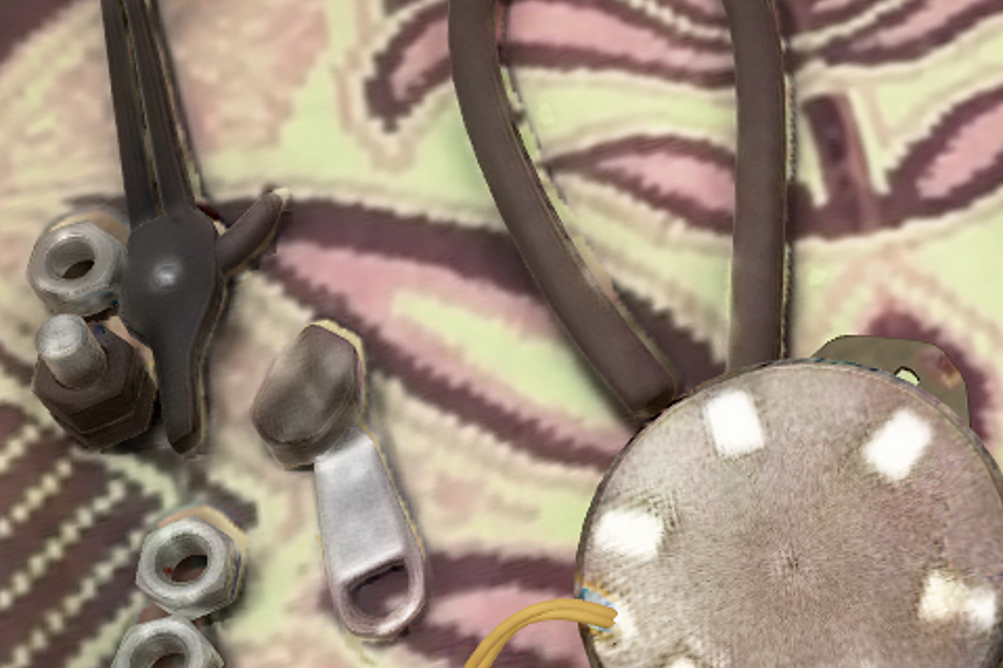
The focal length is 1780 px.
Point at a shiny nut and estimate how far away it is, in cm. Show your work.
Location: (61, 252)
Endpoints: (29, 262), (121, 273)
Size in the image = √((121 − 29)² + (273 − 262)²) = 93 px
Physical size ≈ 1.3 cm
Depth = focal length × physical size ÷ size in the image = 1780 × 1.3 ÷ 93 = 24.9 cm
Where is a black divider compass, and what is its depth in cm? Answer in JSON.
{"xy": [187, 266], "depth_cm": 25.8}
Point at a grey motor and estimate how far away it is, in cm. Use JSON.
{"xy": [817, 499], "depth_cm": 19.2}
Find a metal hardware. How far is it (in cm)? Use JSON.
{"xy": [319, 415], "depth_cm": 24.4}
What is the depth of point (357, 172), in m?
0.271
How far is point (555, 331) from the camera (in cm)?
25.6
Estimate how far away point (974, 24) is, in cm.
27.8
